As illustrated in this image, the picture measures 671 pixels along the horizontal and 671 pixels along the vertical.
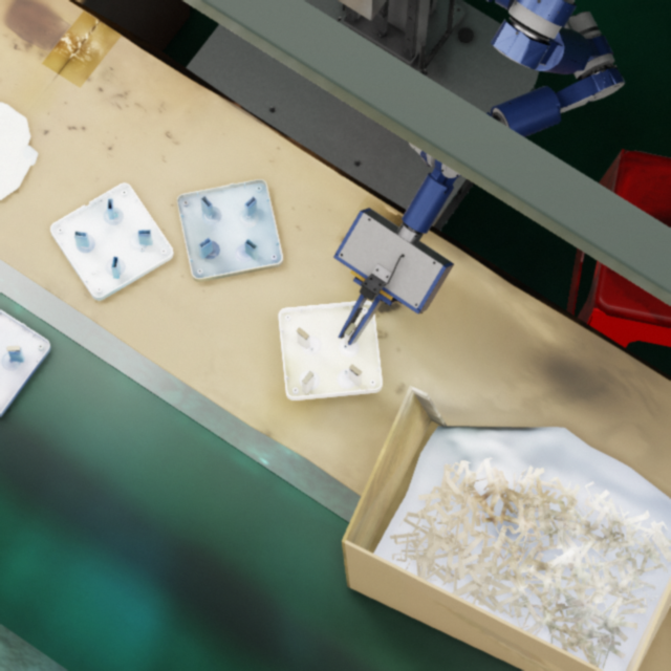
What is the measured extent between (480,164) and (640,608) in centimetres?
98.2

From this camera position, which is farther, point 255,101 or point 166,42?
point 166,42

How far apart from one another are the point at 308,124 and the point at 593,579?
1104mm

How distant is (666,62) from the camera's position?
16.551ft

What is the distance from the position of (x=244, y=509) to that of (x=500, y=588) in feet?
1.318

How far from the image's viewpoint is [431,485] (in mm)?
3943

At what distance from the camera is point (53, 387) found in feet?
13.246

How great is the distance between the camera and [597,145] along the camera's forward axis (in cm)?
498.7

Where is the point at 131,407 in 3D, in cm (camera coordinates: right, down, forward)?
(-30.7, 10.8, 402.7)

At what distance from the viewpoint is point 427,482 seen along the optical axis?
394.7cm

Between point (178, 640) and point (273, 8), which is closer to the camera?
point (273, 8)

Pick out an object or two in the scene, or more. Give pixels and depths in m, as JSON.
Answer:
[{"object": "tan cardboard box", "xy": [432, 605], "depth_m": 3.819}]

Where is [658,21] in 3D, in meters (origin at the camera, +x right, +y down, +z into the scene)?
(0.613, -0.595, 5.073)

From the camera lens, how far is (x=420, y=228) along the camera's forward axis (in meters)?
3.903

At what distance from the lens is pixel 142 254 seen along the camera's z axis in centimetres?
409.7

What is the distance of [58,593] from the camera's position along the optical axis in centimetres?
393.0

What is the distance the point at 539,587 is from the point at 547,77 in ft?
4.712

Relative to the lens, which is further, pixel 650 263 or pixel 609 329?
pixel 609 329
